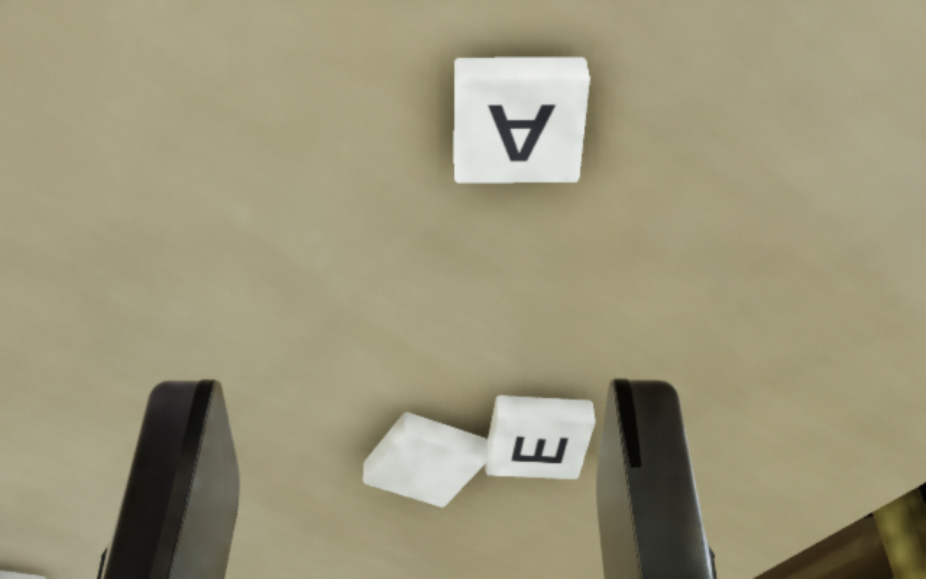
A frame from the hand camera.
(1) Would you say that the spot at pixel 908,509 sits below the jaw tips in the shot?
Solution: Yes.
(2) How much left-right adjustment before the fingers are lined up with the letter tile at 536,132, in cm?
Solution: From here, 1.5 cm to the right.
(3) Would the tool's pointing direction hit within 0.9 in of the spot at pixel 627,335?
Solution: no
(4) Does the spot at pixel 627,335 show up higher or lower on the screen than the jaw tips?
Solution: In the picture, the spot at pixel 627,335 appears higher than the jaw tips.
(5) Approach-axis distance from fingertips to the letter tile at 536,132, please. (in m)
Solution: 0.046 m.
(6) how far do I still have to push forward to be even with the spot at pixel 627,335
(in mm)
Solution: About 53 mm, forward only.
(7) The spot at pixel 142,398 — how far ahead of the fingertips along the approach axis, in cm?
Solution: Around 5.1 cm to go.
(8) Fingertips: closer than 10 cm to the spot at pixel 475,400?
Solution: yes
